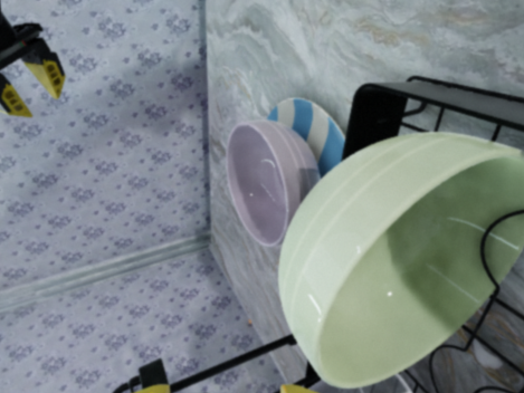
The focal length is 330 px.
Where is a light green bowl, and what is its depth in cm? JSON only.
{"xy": [403, 219], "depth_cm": 24.0}
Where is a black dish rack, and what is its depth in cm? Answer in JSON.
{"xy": [383, 104], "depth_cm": 23.8}
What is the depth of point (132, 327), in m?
0.772
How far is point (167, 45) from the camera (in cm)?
67.9
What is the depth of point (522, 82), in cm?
19.7
